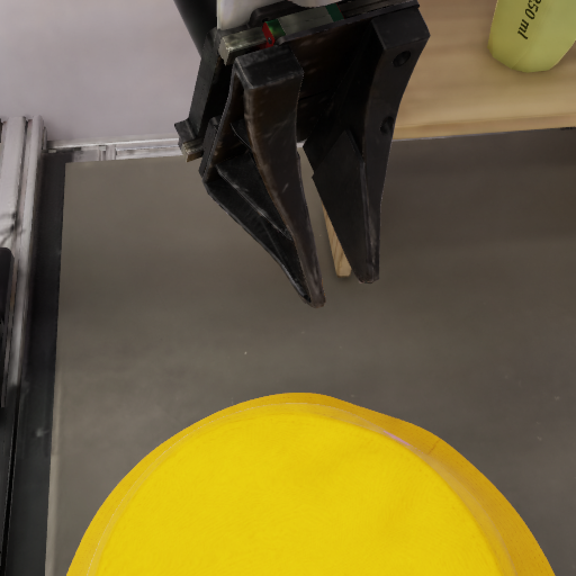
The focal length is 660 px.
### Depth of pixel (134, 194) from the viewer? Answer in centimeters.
75.5 cm.

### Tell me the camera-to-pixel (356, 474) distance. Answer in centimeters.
22.8 cm.

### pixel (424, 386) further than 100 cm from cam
No.

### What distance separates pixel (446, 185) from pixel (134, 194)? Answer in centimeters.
36.6 cm.

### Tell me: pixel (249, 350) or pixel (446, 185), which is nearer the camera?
Pixel (249, 350).

